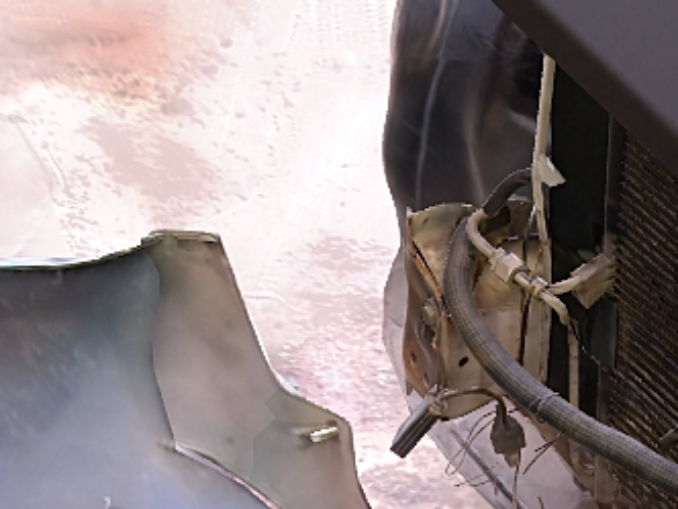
Question: I'd like the distance from the camera to the spot at pixel 448,281. Reply in plain English.
Answer: From where the picture was taken, the spot at pixel 448,281 is about 4.42m away.

Question: Quick one: depth of the spot at pixel 250,387? Reply in plain English.
Answer: The photo places the spot at pixel 250,387 at a depth of 4.96m.

Question: Please tell me the depth of the spot at pixel 262,397 as seen from the camera. Reply in plain English.
Answer: Along the camera's viewing axis, the spot at pixel 262,397 is 4.95m out.

